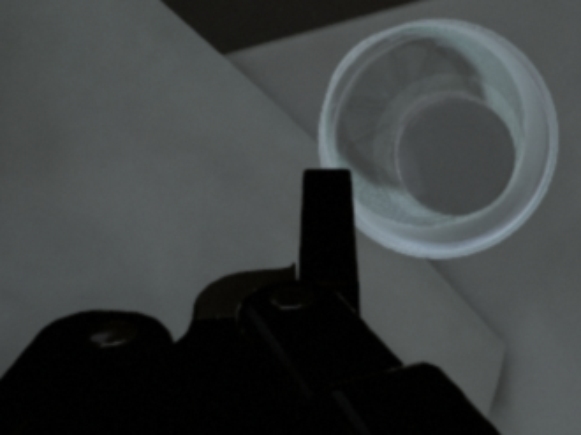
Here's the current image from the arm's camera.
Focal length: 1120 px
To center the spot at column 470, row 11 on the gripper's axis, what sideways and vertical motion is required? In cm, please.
2.7 to the right, 4.3 down

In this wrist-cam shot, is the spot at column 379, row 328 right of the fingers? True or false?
False.

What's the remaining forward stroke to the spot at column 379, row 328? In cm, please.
22.9

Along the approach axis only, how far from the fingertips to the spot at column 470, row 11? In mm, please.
280

